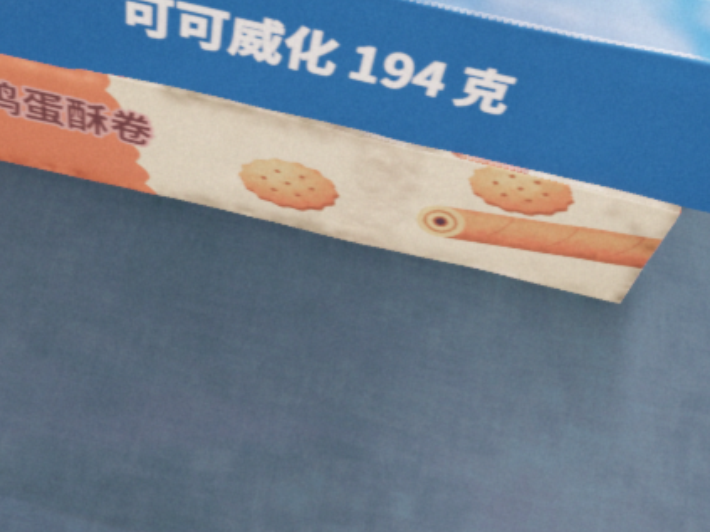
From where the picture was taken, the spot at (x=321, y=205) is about 37.7 cm away.
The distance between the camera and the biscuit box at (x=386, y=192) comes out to 36.5 cm.
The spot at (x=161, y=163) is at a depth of 37.3 cm.
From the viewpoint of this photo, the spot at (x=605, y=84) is 31.3 cm away.
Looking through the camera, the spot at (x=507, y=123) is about 33.2 cm away.
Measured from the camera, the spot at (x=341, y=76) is 32.7 cm away.
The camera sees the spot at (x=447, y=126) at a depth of 33.8 cm.
